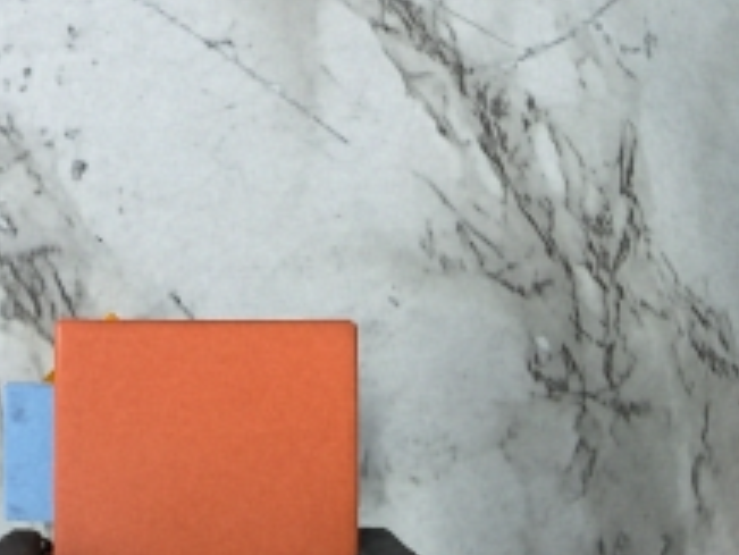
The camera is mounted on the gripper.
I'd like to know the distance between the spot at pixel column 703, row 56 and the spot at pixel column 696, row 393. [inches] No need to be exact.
Roughly 4 inches.
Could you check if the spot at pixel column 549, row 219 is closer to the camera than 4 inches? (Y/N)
N.
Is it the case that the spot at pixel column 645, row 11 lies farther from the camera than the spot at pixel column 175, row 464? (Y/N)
Y.
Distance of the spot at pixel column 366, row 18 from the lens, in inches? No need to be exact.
Roughly 8 inches.
